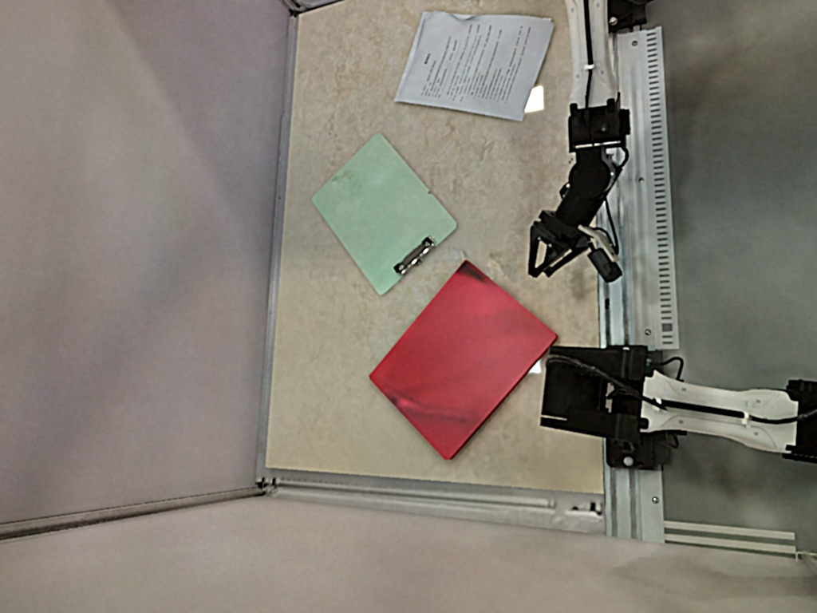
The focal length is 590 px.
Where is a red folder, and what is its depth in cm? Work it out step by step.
Location: (434, 394)
Edges: (407, 420), (512, 297)
Size in the image = √((512 − 407)² + (420 − 297)²) = 162 px
Actual size ≈ 31.0 cm
Depth = focal length × actual size / size in the image = 590 × 31.0 / 162 = 112.9 cm
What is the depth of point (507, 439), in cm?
106.7
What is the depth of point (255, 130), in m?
1.37
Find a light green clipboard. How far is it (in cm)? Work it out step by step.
Location: (398, 215)
Edges: (343, 245), (420, 180)
Size in the image = √((420 − 343)² + (245 − 180)²) = 101 px
Actual size ≈ 21.9 cm
Depth = focal length × actual size / size in the image = 590 × 21.9 / 101 = 127.9 cm
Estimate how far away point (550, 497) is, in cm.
103.4
